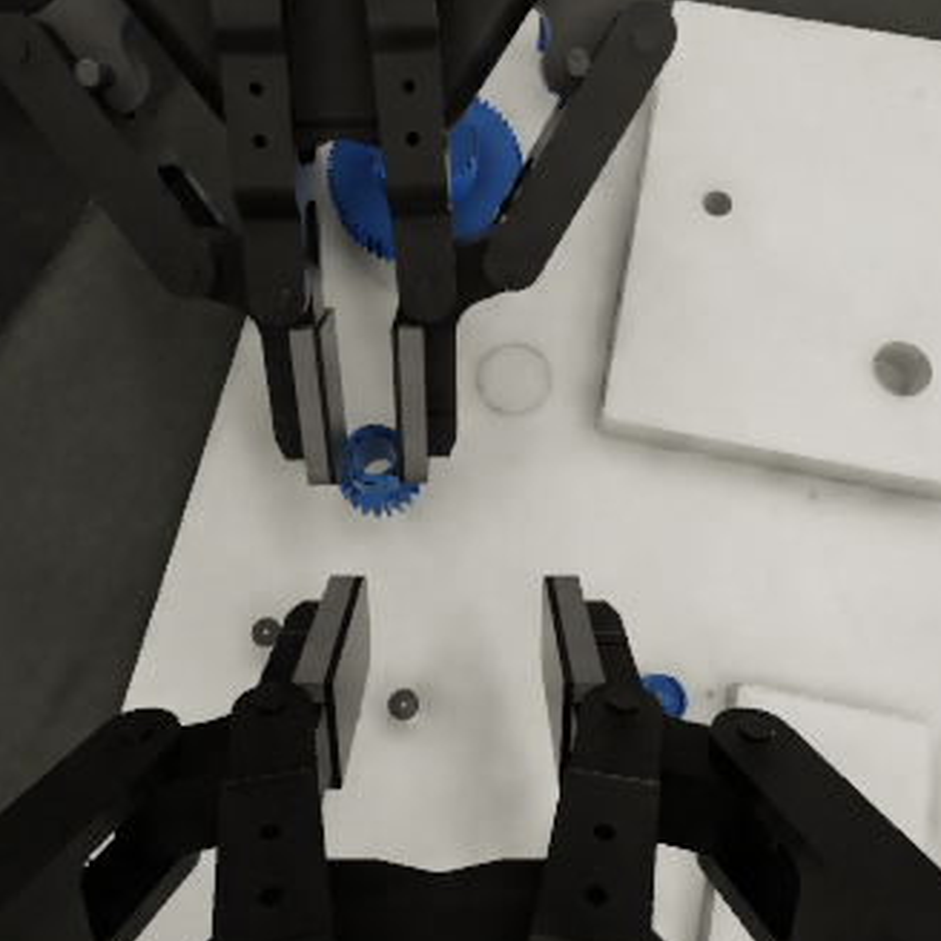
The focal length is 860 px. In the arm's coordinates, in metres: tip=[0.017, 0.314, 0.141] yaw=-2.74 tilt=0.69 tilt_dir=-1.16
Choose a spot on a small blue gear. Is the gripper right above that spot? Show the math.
Small blue gear: at (377, 448)
Where the gripper would land: (463, 659)
Gap right in the image ≈ -0.022 m
Gap up in the image ≈ 0.051 m
Image right, in the arm's axes = (cos(yaw), sin(yaw)) = (cos(-2.74), sin(-2.74)) = (-0.920, -0.391)
Image up, in the arm's axes = (-sin(yaw), cos(yaw)) = (0.391, -0.920)
Move = gap right × image right + gap up × image up = -0.022 × (-0.920, -0.391) + 0.051 × (0.391, -0.920) = (0.040, -0.038) m
Goal = tip + move = (0.017, 0.314) + (0.040, -0.038) = (0.057, 0.276) m
Length of the move = √(0.040² + (-0.038)²) = 0.055 m
Lined up (within 0.02 m)? 0.055 ≥ 0.02, so no
